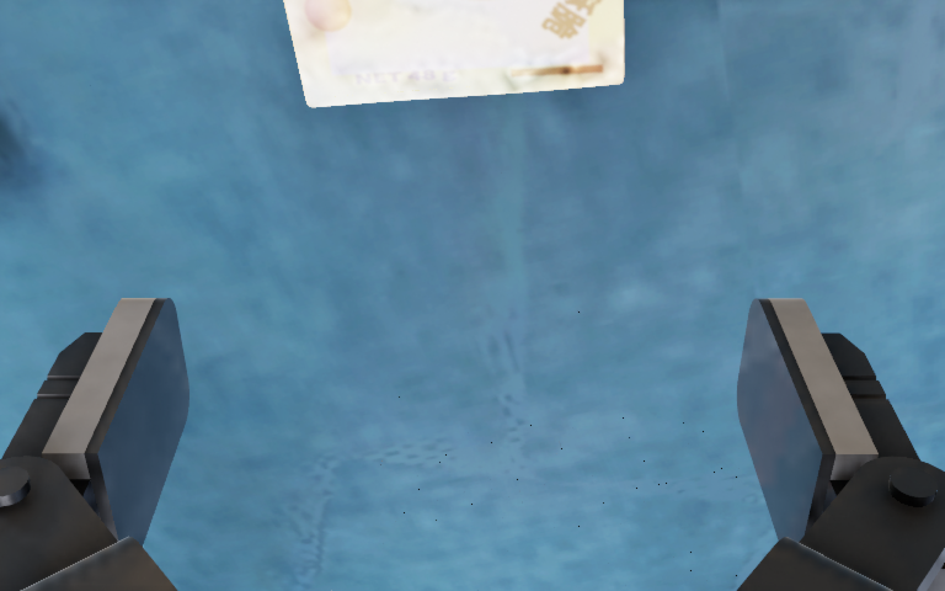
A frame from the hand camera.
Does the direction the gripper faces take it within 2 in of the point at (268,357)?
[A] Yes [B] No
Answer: B
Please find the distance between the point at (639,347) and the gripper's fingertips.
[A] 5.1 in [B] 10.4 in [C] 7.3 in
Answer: C
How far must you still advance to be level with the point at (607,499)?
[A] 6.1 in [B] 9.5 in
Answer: A
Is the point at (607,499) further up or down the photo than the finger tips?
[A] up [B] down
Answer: B
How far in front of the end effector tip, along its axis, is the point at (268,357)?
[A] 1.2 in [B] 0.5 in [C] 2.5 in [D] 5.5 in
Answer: D
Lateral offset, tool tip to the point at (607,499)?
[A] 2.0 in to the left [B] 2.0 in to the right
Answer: B
